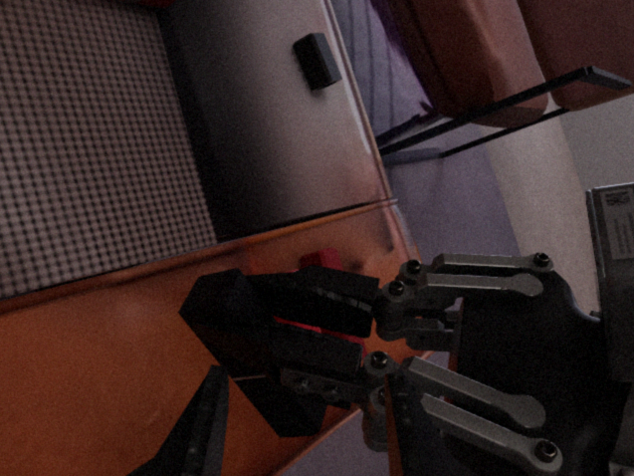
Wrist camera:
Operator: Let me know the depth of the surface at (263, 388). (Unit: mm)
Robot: Approx. 228 millimetres
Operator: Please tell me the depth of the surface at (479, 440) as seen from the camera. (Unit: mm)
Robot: Approx. 167 millimetres
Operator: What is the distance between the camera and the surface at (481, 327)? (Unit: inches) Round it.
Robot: Approx. 8 inches
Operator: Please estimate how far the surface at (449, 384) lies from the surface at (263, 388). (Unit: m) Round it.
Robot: Approx. 0.08 metres
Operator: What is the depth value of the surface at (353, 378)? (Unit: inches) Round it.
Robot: Approx. 7 inches
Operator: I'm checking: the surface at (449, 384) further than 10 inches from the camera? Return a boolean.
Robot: False
